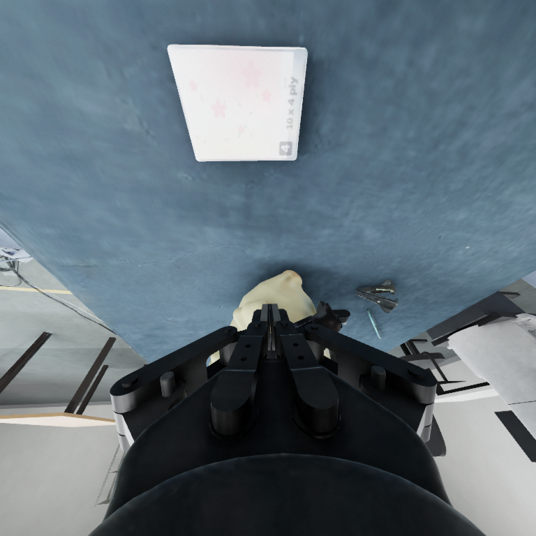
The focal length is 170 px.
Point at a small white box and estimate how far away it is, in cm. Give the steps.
Pixel: (231, 108)
Edges: (181, 102), (302, 102)
Apparent span = 302 - 181 = 121 px
Physical span ≈ 7.1 cm
Depth = focal length * physical span / apparent span = 170 * 7.1 / 121 = 10.0 cm
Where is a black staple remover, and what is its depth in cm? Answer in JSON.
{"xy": [386, 287], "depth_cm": 27.0}
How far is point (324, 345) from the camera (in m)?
0.091
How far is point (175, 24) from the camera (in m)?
0.094
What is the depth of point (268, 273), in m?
0.245
